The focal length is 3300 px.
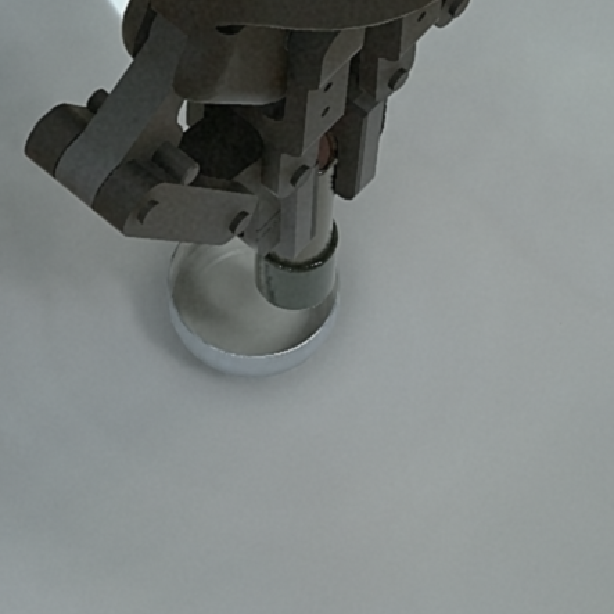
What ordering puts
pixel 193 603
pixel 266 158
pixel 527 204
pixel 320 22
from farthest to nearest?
pixel 527 204
pixel 193 603
pixel 266 158
pixel 320 22

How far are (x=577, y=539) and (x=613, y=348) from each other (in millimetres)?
49

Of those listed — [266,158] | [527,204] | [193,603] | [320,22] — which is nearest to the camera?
[320,22]

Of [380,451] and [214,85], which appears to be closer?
[214,85]

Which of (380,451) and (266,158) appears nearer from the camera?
(266,158)

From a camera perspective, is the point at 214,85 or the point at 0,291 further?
the point at 0,291

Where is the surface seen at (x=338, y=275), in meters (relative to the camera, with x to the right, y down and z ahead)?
(0.007, -0.007, 0.740)

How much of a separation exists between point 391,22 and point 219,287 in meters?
0.143

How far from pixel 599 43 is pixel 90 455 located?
0.154m

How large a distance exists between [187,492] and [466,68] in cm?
12.4

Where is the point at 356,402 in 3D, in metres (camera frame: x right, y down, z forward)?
(0.011, 0.021, 0.742)

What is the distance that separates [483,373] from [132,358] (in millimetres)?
79

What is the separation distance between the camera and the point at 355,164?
0.675 metres

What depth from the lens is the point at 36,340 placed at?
745mm

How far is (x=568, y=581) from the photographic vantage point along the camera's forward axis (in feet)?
2.339

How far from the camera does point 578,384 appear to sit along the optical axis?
0.741 metres

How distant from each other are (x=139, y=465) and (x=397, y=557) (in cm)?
6.1

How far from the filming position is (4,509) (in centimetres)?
72.2

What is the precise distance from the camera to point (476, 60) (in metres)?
0.775

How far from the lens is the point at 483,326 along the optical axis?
0.751 m

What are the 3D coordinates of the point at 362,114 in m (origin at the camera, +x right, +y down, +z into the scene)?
(0.011, -0.038, 0.658)

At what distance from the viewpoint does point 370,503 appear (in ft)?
2.396

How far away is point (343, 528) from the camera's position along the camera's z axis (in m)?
0.727
